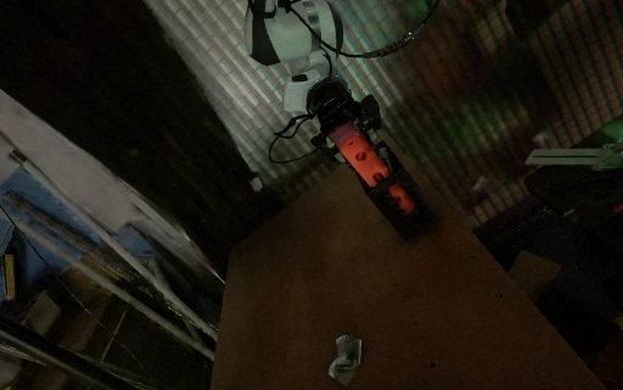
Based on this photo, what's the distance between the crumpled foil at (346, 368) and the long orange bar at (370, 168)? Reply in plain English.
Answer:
Around 31.8 cm, point to point.
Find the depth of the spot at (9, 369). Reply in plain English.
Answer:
The camera is 123.3 cm from the spot at (9, 369).
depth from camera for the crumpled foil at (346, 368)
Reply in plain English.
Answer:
It's roughly 57.9 cm from the lens.
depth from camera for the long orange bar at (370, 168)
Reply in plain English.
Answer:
Estimated at 62.1 cm.
